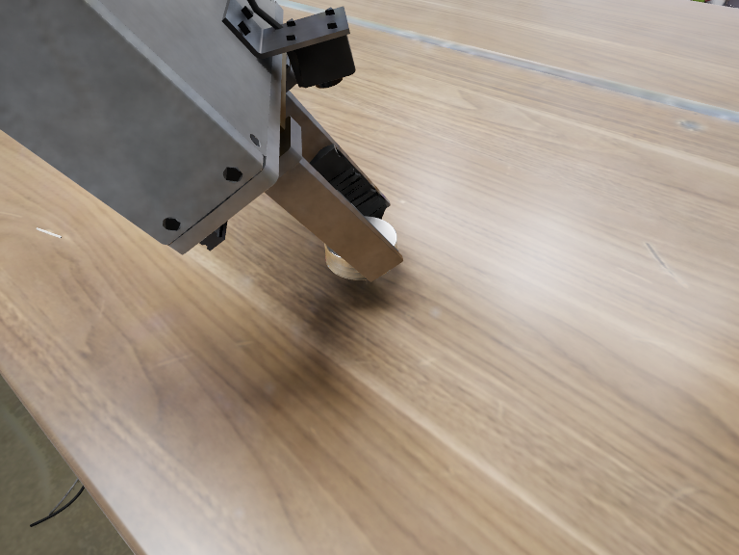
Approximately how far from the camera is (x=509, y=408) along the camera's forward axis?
0.789 ft

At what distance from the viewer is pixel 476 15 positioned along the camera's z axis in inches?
24.35

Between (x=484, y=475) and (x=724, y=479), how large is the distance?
3.55 inches

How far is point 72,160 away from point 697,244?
31.2cm

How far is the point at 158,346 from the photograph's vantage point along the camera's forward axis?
0.275m

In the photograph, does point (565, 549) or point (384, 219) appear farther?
point (384, 219)

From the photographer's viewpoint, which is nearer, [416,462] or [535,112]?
[416,462]

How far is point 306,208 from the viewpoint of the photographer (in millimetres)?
238

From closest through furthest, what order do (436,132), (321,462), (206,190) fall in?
1. (206,190)
2. (321,462)
3. (436,132)

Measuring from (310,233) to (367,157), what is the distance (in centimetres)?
9.4

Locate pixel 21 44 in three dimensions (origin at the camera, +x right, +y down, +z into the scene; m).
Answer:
(-0.083, -0.055, 0.133)

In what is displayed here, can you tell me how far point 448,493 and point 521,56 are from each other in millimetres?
443

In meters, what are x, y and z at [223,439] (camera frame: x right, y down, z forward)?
(-0.061, 0.068, 0.235)

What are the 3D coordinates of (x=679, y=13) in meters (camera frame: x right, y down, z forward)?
(0.332, -0.282, 0.598)

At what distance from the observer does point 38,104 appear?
0.143 meters

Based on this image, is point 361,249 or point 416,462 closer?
point 416,462

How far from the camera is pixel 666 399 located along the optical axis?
240 mm

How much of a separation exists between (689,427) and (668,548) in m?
0.055

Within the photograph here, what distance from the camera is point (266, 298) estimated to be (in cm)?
29.8

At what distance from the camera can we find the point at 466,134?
0.421 meters

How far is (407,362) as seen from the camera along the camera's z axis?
0.261 metres

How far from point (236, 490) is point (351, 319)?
0.100 metres

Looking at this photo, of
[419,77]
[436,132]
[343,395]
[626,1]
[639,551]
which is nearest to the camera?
[639,551]
